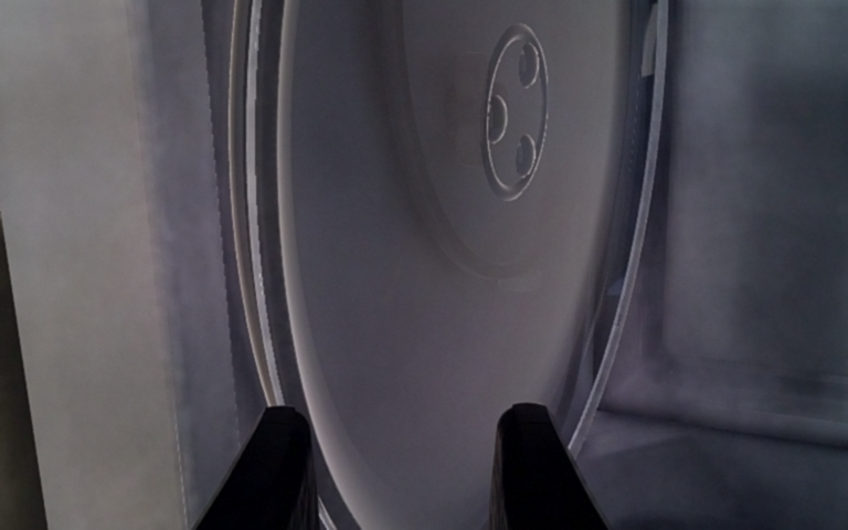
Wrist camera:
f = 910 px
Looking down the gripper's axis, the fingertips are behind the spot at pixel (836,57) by 23.0 cm.
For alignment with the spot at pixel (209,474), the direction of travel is left.
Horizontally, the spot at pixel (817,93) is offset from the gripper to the right.
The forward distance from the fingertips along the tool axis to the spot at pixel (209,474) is 2.2 cm.
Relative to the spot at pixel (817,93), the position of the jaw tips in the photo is lower.
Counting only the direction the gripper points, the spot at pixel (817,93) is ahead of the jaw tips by 22.8 cm.
